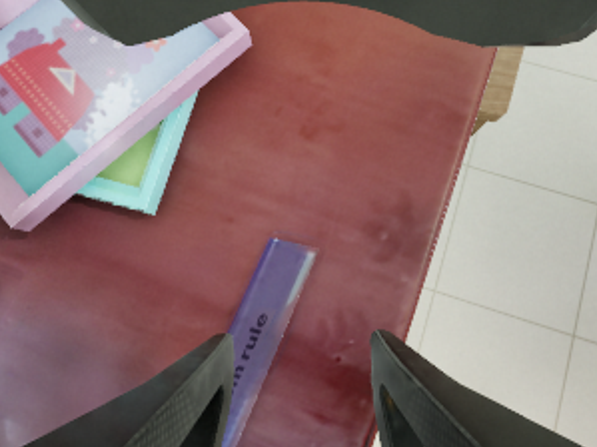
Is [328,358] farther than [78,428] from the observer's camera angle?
Yes

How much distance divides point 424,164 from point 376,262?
72 millimetres

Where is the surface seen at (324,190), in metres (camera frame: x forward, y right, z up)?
(0.215, 0.017, 0.020)

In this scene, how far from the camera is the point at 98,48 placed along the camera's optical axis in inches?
8.70

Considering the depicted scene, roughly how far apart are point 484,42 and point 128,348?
232 millimetres

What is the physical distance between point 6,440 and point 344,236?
23.7cm

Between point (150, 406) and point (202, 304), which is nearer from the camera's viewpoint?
point (150, 406)

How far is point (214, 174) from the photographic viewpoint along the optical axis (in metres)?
0.22

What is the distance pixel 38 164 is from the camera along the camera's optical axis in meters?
0.21

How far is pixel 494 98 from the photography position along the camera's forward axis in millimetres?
589

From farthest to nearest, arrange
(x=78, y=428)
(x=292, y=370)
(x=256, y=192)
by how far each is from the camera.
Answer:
(x=256, y=192) > (x=292, y=370) > (x=78, y=428)

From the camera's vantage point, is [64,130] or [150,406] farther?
[64,130]

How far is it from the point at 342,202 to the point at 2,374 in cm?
23.6

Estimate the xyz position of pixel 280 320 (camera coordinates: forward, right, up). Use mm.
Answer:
(196, -11, -60)

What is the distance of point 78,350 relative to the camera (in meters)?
0.20

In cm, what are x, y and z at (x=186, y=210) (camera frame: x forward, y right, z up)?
(21.5, -7.3, 0.7)

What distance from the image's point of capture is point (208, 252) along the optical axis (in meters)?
0.21

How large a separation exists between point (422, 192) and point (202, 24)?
18.1 cm

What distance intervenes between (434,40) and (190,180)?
0.638 feet

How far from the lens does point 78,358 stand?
198mm

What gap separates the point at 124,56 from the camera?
0.22m

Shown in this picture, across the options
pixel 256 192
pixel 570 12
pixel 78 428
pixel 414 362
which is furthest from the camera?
pixel 256 192

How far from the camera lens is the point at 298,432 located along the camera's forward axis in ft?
0.61
